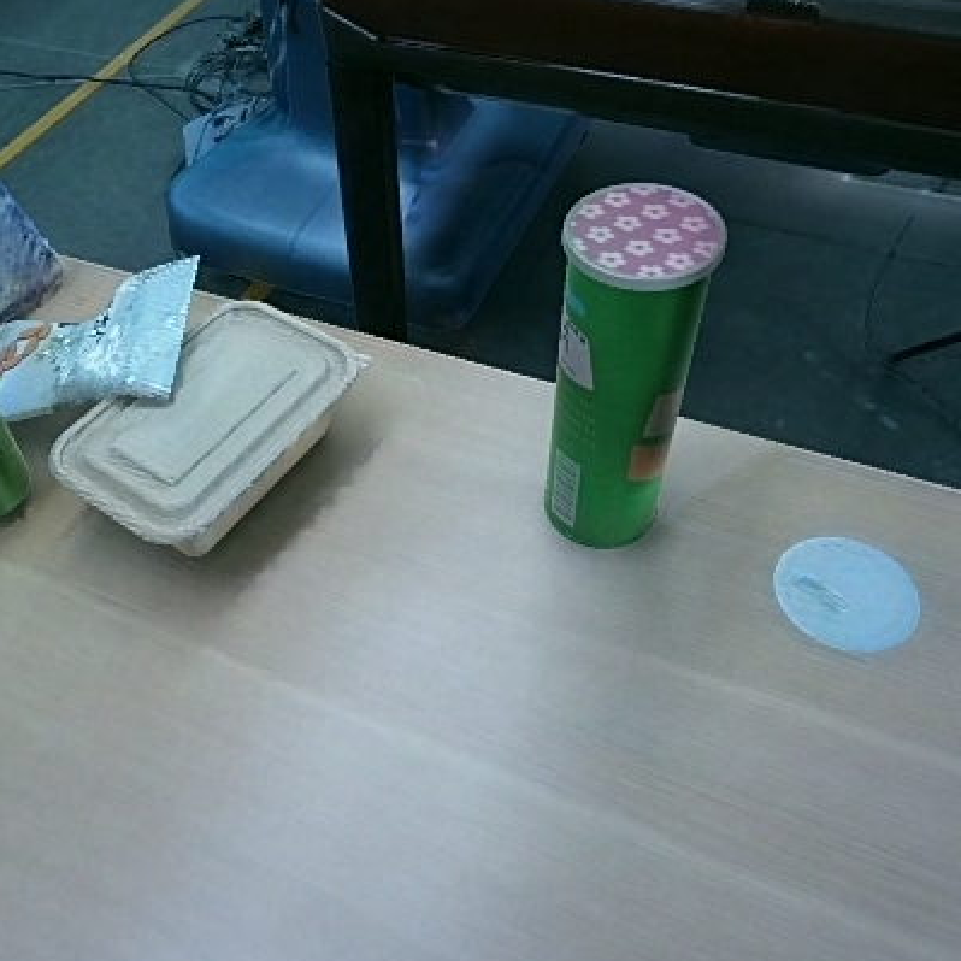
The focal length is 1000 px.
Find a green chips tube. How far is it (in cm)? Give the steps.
Location: (617, 362)
Edges: (554, 401), (676, 414)
Size in pixels = √((676 - 554)² + (414 - 401)²) = 123 px
Physical size ≈ 6.1 cm
Distance from the camera = focal length · physical size / size in pixels = 1000 · 6.1 / 123 = 49.6 cm
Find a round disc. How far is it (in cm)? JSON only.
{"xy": [808, 576], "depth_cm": 54.8}
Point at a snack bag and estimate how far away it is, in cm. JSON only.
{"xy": [152, 340], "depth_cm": 62.1}
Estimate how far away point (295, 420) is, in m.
0.59
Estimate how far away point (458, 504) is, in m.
0.61
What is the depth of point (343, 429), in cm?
65.5
